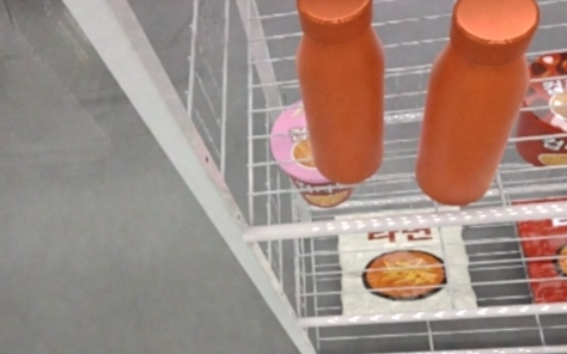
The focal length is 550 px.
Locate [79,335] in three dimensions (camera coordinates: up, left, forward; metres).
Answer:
(-0.285, 0.366, 0.979)

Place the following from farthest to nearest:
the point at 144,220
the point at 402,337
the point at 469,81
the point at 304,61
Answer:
1. the point at 144,220
2. the point at 402,337
3. the point at 304,61
4. the point at 469,81

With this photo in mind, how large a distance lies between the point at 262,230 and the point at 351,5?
16.7cm

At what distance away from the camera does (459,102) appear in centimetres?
26.7

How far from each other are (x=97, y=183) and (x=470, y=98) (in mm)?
978

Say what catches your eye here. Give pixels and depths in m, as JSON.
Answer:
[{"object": "orange red container", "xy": [355, 78], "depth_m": 0.282}, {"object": "bottle", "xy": [461, 87], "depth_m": 0.263}]

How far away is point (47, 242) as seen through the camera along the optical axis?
107.6cm

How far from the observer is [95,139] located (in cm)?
117.2

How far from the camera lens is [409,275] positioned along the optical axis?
0.833m

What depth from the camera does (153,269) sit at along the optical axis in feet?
3.331

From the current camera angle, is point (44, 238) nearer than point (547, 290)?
No

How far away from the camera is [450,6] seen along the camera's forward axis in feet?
3.900

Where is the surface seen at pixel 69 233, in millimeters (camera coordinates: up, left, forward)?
(-112, 420, 1077)

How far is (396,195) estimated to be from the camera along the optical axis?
1.010 meters

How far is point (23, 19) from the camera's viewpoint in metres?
1.374

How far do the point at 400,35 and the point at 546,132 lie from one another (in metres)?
0.651

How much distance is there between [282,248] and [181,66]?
496mm
